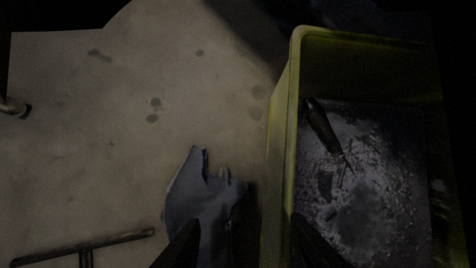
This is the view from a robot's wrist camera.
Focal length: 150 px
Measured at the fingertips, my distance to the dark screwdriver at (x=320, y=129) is 10 in.
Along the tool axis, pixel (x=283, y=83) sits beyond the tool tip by 6 in.
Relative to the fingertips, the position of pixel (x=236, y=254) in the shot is lower.
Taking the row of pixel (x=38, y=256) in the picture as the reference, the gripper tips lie above it.
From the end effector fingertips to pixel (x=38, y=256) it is 15 in.
